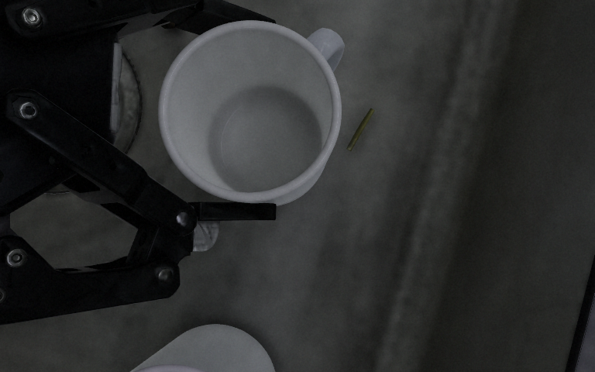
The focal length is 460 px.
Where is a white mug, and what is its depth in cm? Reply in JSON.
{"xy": [263, 77], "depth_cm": 22.9}
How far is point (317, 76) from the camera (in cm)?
18.1
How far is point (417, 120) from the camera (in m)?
0.277
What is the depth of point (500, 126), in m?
0.235
